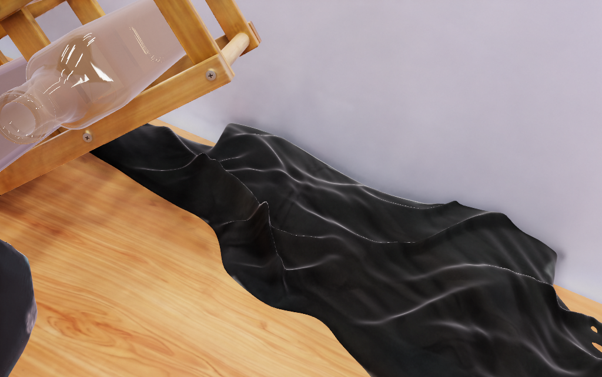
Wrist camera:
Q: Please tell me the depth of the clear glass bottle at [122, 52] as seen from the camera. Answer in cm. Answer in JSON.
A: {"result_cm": 41.9}
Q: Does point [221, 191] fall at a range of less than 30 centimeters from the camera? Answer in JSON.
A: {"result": false}
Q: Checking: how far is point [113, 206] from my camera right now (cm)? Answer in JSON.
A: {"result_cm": 55.3}
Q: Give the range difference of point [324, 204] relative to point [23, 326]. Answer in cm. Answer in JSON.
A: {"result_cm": 52.8}
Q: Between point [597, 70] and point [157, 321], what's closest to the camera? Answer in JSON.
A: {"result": "point [157, 321]"}
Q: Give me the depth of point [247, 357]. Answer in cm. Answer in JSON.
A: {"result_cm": 43.7}
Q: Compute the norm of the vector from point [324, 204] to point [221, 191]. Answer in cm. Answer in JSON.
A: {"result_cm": 10.1}
